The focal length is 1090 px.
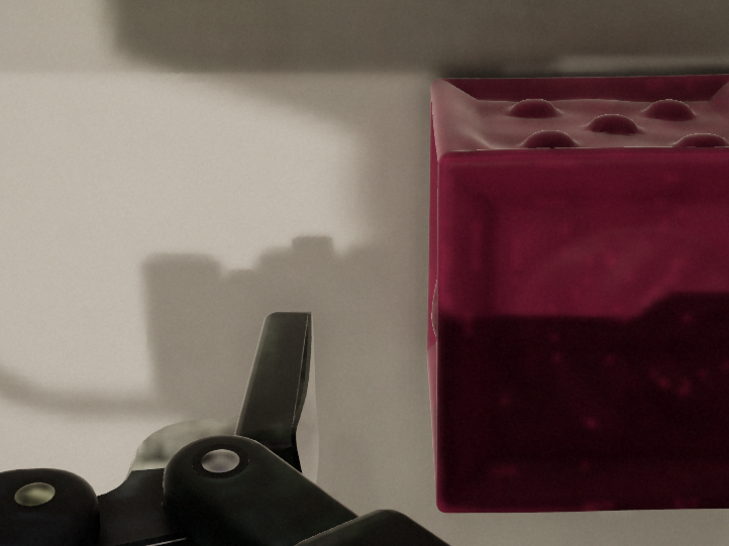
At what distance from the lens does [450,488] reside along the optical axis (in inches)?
6.17

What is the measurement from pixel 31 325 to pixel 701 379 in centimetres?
12.4

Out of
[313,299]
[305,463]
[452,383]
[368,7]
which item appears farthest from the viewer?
[313,299]

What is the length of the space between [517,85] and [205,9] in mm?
54

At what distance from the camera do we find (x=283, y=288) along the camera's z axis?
20.4cm

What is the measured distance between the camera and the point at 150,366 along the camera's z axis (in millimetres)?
211

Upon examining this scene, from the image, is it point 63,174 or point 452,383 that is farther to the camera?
point 63,174

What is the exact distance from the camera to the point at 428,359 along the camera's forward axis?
20.1 centimetres

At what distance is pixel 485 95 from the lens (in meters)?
0.183

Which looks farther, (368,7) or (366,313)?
(366,313)

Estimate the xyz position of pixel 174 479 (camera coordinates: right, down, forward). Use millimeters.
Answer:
(-20, 21, 112)

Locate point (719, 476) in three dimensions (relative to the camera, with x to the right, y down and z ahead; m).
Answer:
(0.051, 0.029, 0.156)

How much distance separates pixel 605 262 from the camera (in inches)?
5.77

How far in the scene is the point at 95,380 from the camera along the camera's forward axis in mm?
213

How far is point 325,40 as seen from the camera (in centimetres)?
18.6

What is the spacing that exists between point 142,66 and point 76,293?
46 mm
